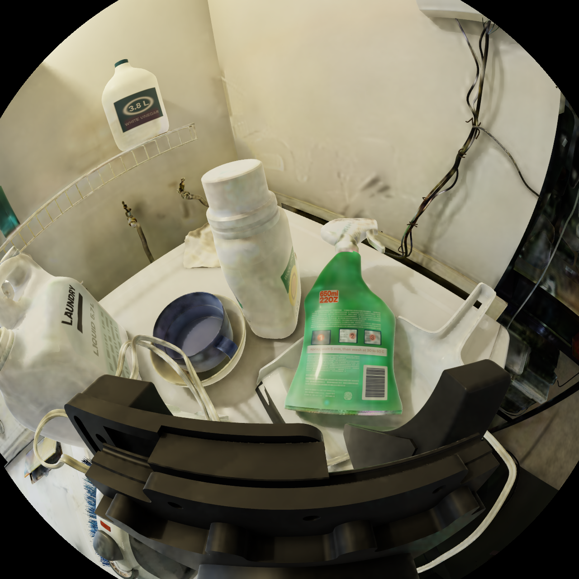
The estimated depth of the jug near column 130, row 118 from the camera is 36 cm.
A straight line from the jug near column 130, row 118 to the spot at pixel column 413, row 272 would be 72 cm long.
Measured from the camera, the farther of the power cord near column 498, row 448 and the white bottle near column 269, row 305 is the white bottle.
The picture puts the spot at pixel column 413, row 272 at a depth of 37 cm.
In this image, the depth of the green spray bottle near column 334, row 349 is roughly 22 cm.
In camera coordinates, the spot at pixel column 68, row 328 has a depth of 18 cm.
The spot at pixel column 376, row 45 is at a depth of 23 cm.
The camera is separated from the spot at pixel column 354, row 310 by 24 cm.
